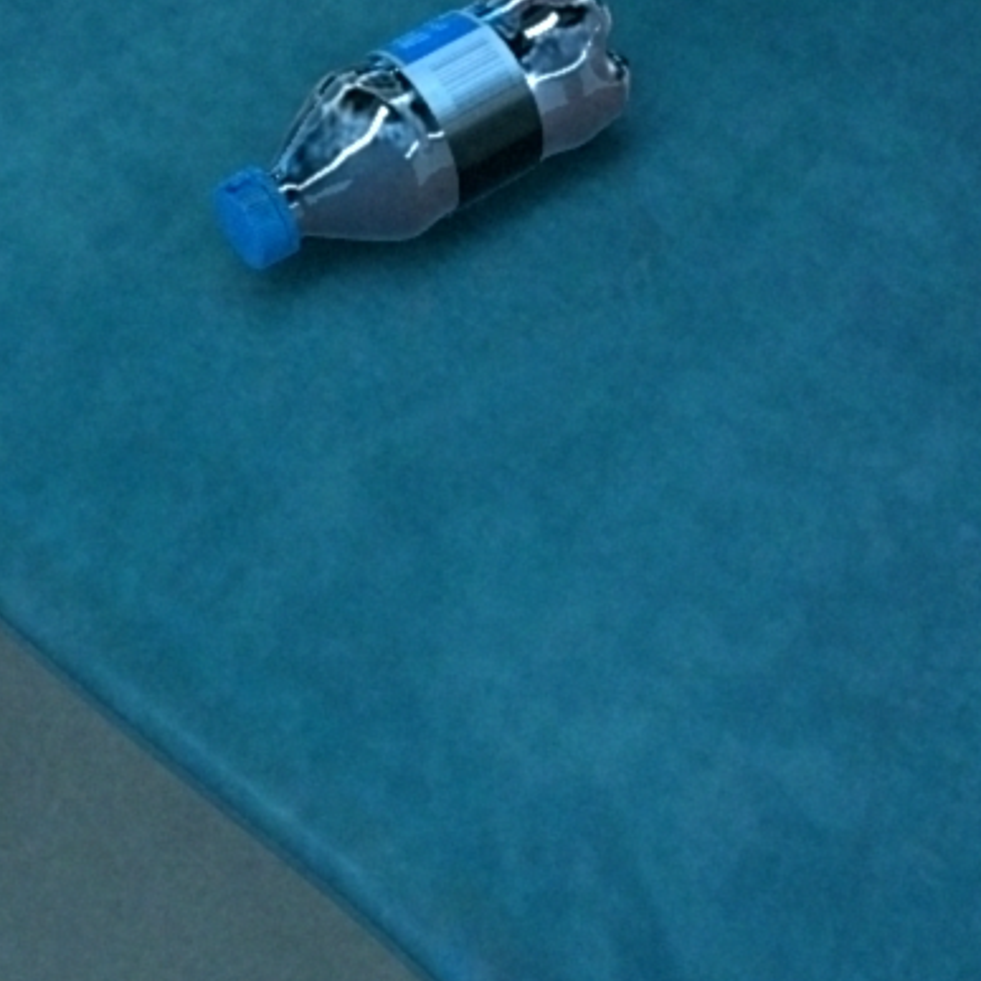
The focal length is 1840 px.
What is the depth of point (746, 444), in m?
0.602
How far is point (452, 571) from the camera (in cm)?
57.2
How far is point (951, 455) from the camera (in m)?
0.604
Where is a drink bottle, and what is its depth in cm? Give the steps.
Location: (543, 46)
Edge pixels: (286, 200), (613, 25)
Apparent span = sqrt((613 - 286)^2 + (200 - 25)^2) = 371 px
Actual span ≈ 12.6 cm
Depth = focal length * actual span / apparent span = 1840 * 12.6 / 371 = 62.5 cm
